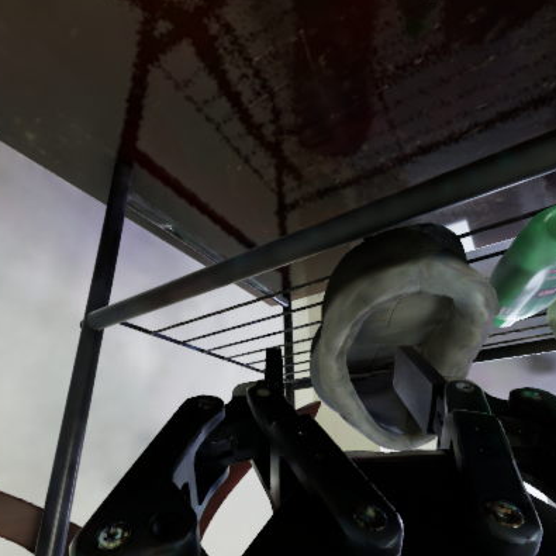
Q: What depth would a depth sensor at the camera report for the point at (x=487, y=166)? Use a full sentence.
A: The picture puts the point at (x=487, y=166) at a depth of 0.138 m.
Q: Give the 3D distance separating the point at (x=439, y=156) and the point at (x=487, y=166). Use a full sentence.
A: The point at (x=439, y=156) and the point at (x=487, y=166) are 0.210 m apart.
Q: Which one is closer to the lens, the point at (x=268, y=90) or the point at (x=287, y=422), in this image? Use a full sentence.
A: Of the point at (x=287, y=422) and the point at (x=268, y=90), the one nearer the lens is the point at (x=287, y=422).
